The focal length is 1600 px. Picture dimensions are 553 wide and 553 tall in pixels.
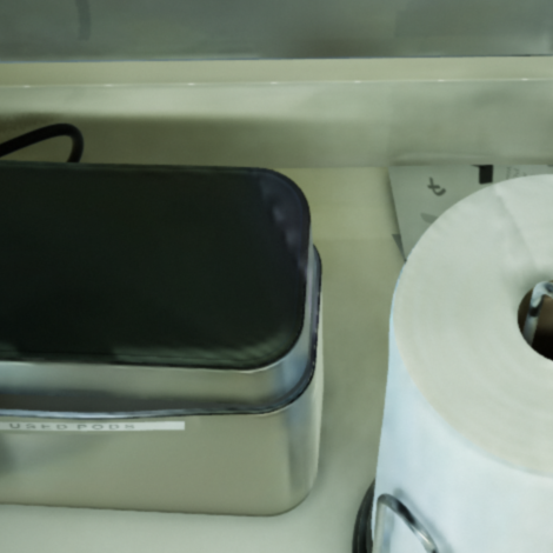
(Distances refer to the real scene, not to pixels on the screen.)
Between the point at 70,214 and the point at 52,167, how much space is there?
3.1cm

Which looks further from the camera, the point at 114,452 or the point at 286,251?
the point at 114,452

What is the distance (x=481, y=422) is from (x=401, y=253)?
41.2cm

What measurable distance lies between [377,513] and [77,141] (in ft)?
1.119

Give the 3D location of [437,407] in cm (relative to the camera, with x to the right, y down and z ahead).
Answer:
(6.8, 5.5, 67.6)

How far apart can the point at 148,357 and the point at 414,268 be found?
0.168m

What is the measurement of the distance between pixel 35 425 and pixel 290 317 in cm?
15.5

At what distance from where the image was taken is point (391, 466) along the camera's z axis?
79.2 cm

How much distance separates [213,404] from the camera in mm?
1024

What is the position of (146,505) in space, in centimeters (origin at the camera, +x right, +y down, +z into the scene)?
(-8.0, 14.0, 98.2)

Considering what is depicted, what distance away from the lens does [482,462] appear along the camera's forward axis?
67.6 centimetres

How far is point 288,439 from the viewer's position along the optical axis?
2.908 ft

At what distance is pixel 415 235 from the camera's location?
107.6 cm

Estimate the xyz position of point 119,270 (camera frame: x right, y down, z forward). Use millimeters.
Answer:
(-81, -3, 834)

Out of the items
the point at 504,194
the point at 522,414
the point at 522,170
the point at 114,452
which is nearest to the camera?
the point at 522,414

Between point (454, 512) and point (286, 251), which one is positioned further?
point (286, 251)

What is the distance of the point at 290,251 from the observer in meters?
0.833

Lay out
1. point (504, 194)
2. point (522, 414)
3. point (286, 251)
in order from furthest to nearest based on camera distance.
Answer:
point (286, 251) > point (504, 194) > point (522, 414)

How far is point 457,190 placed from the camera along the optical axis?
108.9cm

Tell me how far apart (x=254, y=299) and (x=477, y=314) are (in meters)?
0.161

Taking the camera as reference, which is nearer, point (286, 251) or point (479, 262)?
point (479, 262)

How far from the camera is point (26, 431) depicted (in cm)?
87.3

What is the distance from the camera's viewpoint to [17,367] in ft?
2.699
